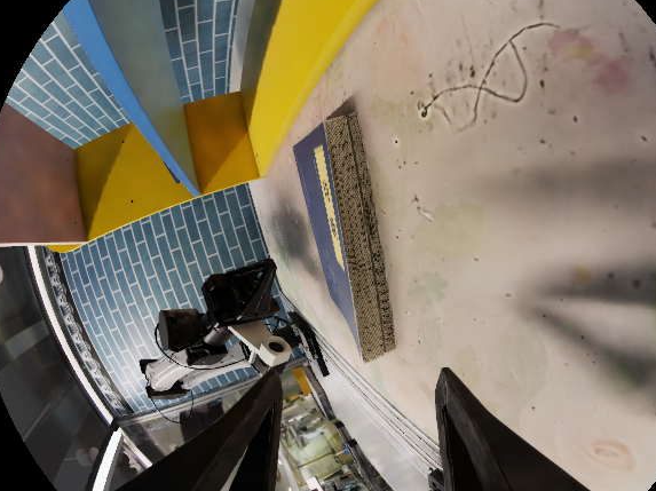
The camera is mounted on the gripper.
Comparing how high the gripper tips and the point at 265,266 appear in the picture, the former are lower.
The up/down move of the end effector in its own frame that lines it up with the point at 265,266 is 6.1 cm down.
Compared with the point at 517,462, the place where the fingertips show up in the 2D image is higher.
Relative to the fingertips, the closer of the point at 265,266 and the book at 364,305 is the book at 364,305.
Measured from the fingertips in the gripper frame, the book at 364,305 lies 0.5 cm to the right, 3.0 cm down and 9.2 cm forward.
